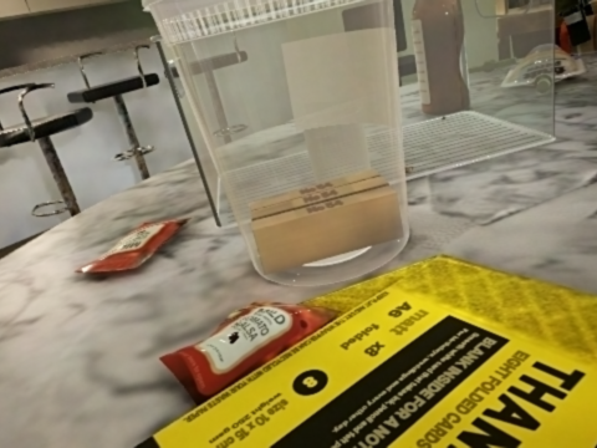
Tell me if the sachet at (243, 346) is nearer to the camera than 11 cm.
No.
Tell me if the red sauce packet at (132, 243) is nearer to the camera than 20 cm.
No.
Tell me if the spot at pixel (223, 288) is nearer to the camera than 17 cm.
No.
